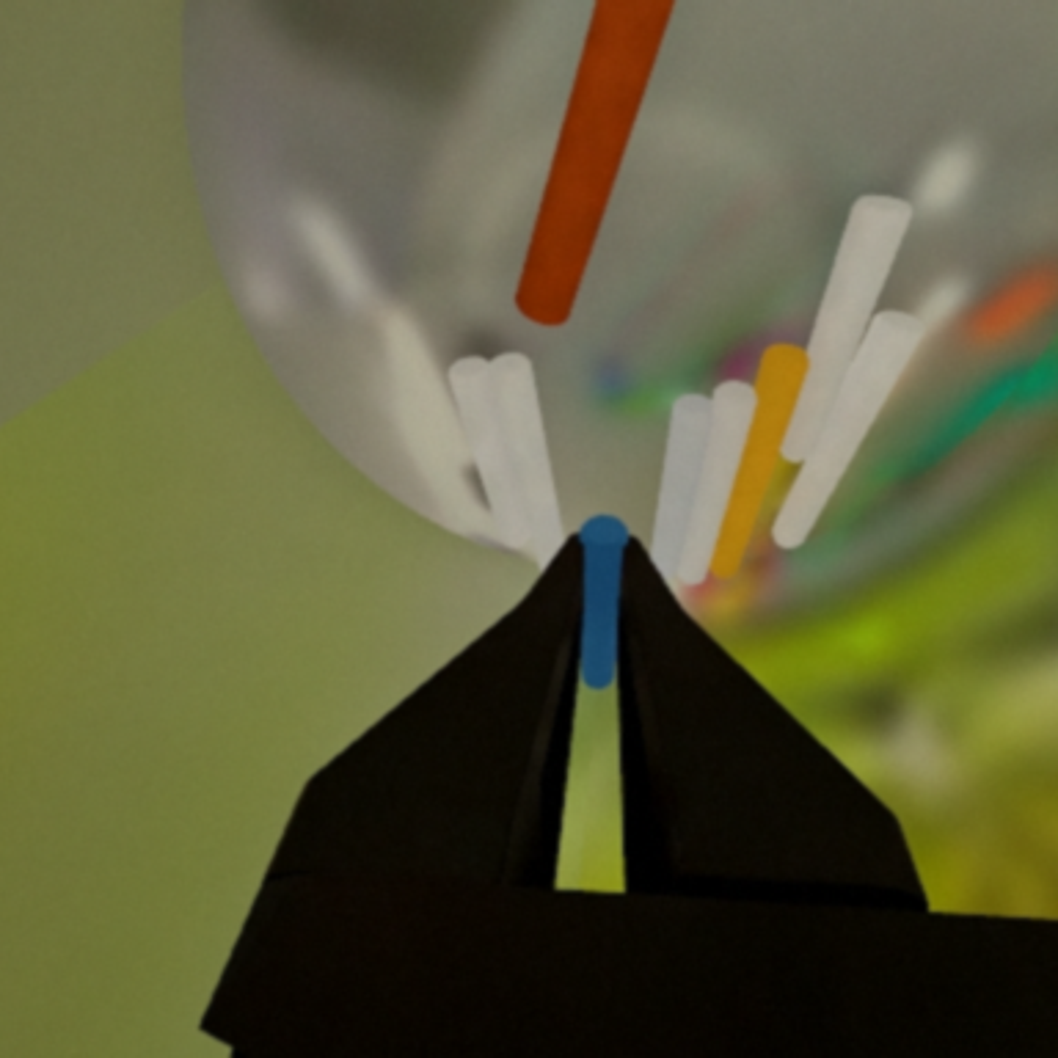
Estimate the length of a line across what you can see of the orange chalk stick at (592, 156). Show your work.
Physical span ≈ 1.0 cm
Opposite edges: (557, 145), (619, 166)
Apparent span = √((619 − 557)² + (166 − 145)²) = 65 px
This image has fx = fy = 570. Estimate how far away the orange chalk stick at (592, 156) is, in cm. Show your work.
Distance = focal length × physical span ÷ apparent span = 570 × 1.0 ÷ 65 = 8.8 cm
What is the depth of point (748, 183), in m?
0.10
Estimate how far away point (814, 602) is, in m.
0.15
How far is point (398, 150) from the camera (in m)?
0.10
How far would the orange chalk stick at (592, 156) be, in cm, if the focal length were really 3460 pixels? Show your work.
Distance = focal length × physical span ÷ apparent span = 3460 × 1.0 ÷ 65 = 53.2 cm
